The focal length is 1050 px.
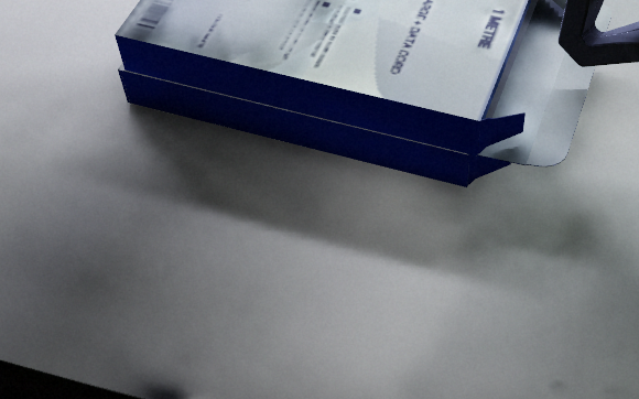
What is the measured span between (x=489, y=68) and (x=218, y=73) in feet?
0.35

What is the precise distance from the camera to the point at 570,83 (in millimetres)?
415

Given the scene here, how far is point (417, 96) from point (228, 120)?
0.09 metres

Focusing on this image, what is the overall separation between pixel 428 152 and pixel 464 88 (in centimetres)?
3.0

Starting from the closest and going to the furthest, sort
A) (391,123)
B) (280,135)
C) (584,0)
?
1. (584,0)
2. (391,123)
3. (280,135)

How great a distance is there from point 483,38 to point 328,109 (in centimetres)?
6.7

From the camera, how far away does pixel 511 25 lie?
0.41 m

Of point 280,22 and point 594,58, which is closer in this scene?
point 594,58

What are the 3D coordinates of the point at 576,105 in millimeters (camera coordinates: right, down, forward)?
(101, -37, 406)

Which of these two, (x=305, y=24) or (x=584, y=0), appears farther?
(x=305, y=24)

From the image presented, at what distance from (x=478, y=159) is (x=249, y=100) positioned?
3.74 inches

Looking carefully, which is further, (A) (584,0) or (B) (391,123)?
(B) (391,123)

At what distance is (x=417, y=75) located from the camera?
39.9 centimetres

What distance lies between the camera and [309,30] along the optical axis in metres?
0.42

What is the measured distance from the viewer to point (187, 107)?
44.2 cm

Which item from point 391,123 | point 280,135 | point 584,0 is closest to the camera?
point 584,0

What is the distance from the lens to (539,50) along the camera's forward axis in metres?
0.43

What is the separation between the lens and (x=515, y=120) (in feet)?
1.28

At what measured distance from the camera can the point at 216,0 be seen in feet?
1.42

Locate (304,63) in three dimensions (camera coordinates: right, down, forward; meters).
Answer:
(-0.006, -0.053, 0.407)

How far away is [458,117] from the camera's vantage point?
38.5 centimetres

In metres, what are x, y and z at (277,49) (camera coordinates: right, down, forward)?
(-0.017, -0.059, 0.413)

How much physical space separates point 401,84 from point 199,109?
0.301 feet
